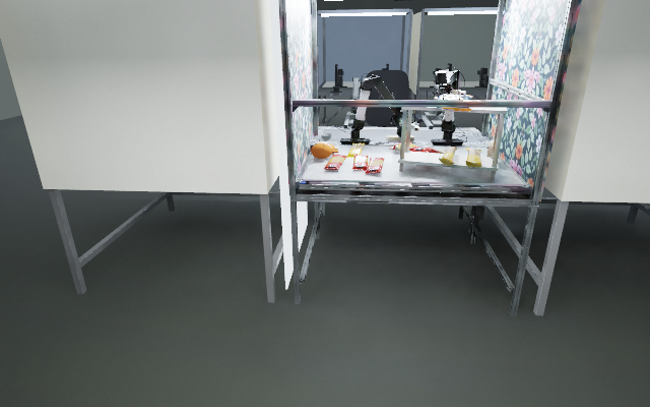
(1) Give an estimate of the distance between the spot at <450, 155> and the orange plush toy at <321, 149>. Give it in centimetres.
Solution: roughly 73 cm
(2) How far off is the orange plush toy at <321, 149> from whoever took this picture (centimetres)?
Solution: roughly 244 cm
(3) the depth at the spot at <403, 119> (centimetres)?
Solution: roughly 214 cm
